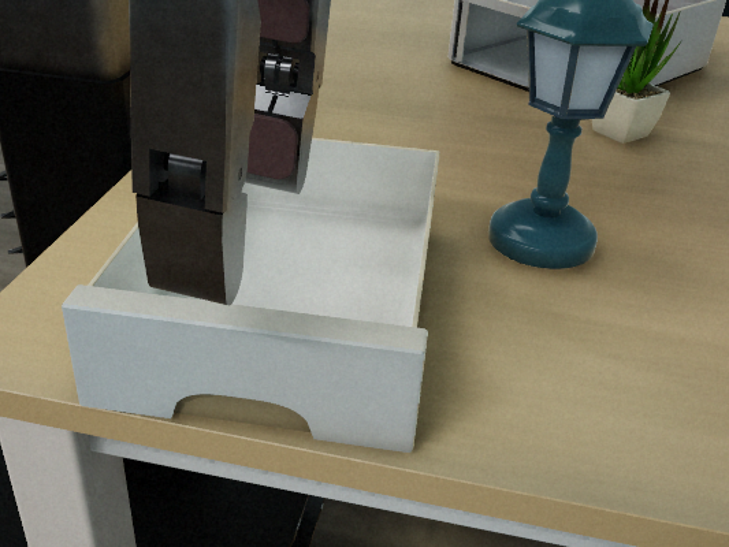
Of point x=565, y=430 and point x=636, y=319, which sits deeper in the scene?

Point x=636, y=319

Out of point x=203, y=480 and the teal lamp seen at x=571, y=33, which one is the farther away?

Point x=203, y=480

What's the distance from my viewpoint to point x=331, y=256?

53.5 centimeters

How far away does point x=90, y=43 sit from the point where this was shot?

71.6 centimeters

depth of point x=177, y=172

27.8 centimeters

